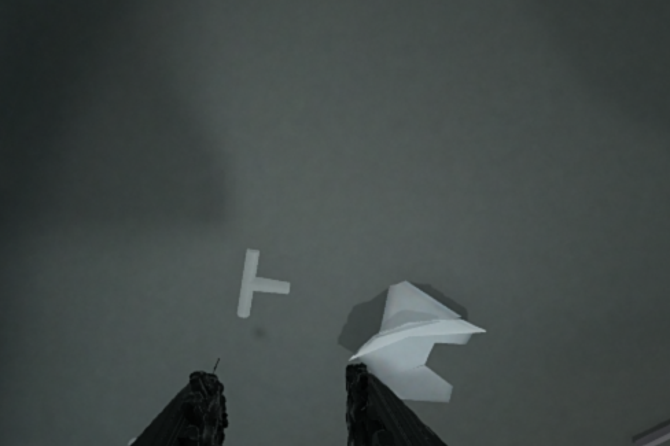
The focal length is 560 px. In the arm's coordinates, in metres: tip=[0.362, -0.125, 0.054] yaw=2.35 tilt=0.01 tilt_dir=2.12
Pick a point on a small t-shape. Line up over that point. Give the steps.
Small t-shape: pixel (257, 284)
Spot straight below the gripper: (278, 260)
Offset right in the picture ≈ -0.006 m
Offset up in the picture ≈ -0.006 m
Picture right, in the arm's axes = (cos(yaw), sin(yaw)) = (cos(2.35), sin(2.35)) = (-0.703, 0.711)
Picture up, in the arm's axes = (-sin(yaw), cos(yaw)) = (-0.711, -0.703)
Move = offset right × picture right + offset up × picture up = -0.006 × (-0.703, 0.711) + (-0.006) × (-0.711, -0.703) = (0.008, 0.000) m
New position = tip + move = (0.362, -0.125) + (0.008, 0.000) = (0.370, -0.125) m
Length of the move = √(0.008² + 0.000²) = 0.008 m
Lined up already (within 0.02 m)? 0.008 < 0.02, so yes
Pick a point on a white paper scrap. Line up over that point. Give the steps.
White paper scrap: pixel (389, 347)
Spot straight below the gripper: (278, 260)
Offset right in the picture ≈ 0.029 m
Offset up in the picture ≈ -0.026 m
Picture right, in the arm's axes = (cos(yaw), sin(yaw)) = (cos(2.35), sin(2.35)) = (-0.703, 0.711)
Picture up, in the arm's axes = (-sin(yaw), cos(yaw)) = (-0.711, -0.703)
Move = offset right × picture right + offset up × picture up = 0.029 × (-0.703, 0.711) + (-0.026) × (-0.711, -0.703) = (-0.002, 0.039) m
New position = tip + move = (0.362, -0.125) + (-0.002, 0.039) = (0.360, -0.086) m
Length of the move = √((-0.002)² + 0.039²) = 0.039 m
Lined up already (within 0.02 m)? 0.039 ≥ 0.02, so no
